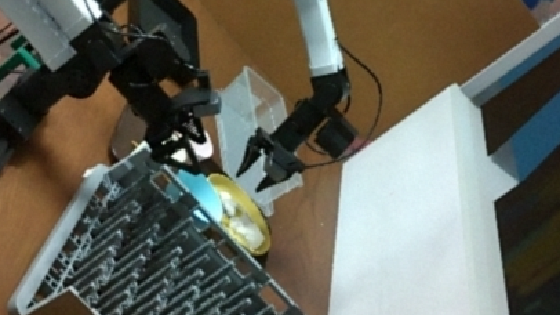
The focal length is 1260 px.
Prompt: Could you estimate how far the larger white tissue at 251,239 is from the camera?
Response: 2.48 m.

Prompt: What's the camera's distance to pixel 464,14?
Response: 3.03 m.

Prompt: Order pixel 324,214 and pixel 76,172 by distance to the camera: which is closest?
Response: Pixel 76,172.

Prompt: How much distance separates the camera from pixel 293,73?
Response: 3.15 m.

